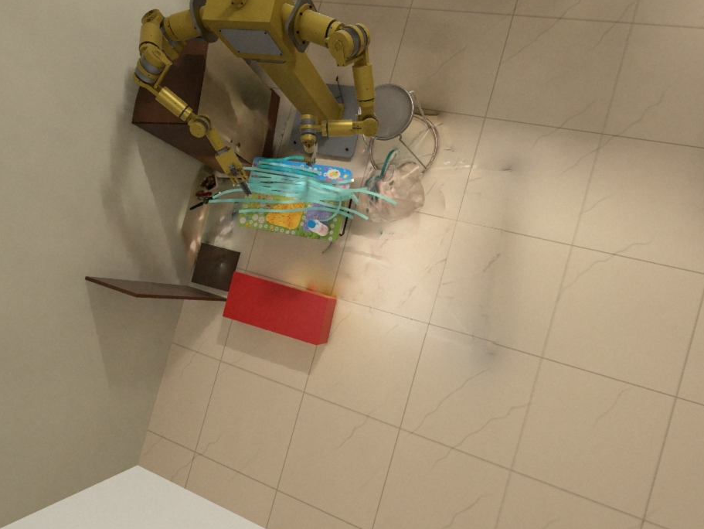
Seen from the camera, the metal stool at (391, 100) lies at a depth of 199 centimeters.
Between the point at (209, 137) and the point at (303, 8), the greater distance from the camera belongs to the point at (209, 137).
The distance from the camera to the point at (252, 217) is 231 centimeters.
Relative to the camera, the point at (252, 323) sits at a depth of 239 centimeters.
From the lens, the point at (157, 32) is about 169 centimeters away.
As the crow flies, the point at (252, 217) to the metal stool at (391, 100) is 98 centimeters.
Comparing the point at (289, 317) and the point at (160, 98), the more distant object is the point at (289, 317).
